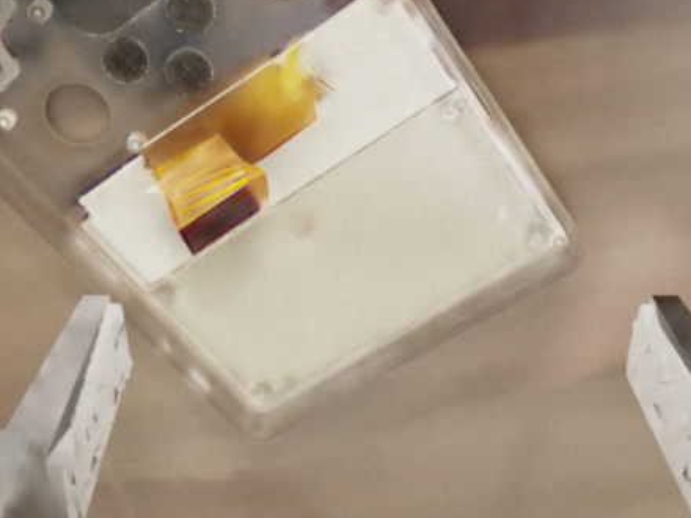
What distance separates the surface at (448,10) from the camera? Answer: 6.5 in
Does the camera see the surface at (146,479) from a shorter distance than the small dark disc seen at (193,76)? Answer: Nope
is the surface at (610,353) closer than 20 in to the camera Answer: Yep
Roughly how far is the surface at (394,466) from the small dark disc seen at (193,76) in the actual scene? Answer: 4.3 in
